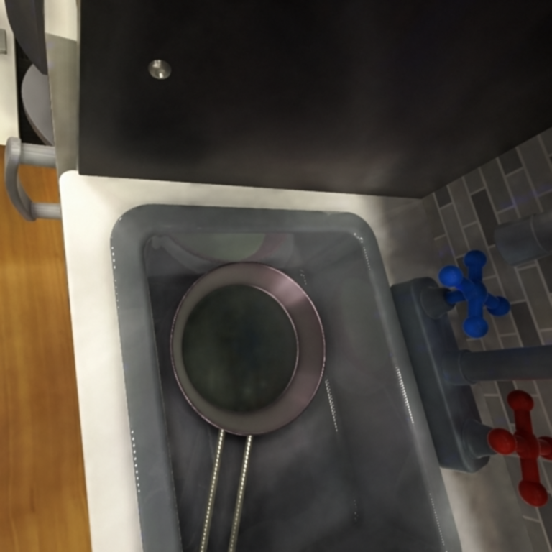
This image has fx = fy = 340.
From the camera's point of view, is the red tap @ [527, 449] more than 10 cm away?
=> Yep
From the camera's point of view, is the pan @ [246, 354] more than 20 cm away?
=> Yep
From the camera's point of view, is the blue tap @ [474, 259] more than 46 cm away?
=> Nope
